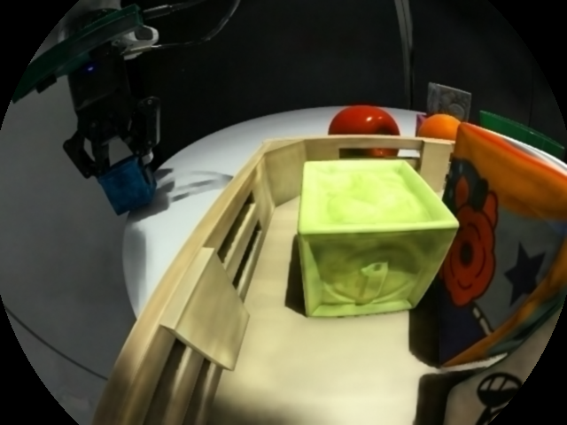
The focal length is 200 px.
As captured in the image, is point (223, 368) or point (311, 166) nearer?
point (223, 368)

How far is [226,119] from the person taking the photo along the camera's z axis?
970 millimetres

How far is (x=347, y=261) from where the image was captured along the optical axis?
0.065 m

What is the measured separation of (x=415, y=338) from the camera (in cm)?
6.5

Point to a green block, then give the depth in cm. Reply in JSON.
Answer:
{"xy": [358, 232], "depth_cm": 5.4}

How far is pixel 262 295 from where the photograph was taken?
100mm

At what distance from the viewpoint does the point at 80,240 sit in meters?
0.487

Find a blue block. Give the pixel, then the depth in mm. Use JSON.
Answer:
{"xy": [130, 194], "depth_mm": 191}

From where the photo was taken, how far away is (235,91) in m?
0.881

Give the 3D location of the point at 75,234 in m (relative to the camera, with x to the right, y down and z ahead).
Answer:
(-0.771, 0.081, 0.468)

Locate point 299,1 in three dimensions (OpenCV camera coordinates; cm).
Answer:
(7.8, -100.0, 58.6)

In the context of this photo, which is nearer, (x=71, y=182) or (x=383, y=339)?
(x=383, y=339)

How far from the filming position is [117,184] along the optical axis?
178 millimetres

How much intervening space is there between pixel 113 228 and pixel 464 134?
1044 millimetres

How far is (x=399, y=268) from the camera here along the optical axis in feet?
0.213

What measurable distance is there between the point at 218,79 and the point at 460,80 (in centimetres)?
137.5

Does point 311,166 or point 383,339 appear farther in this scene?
point 311,166

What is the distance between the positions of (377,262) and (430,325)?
0.051m

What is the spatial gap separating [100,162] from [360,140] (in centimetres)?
27.7
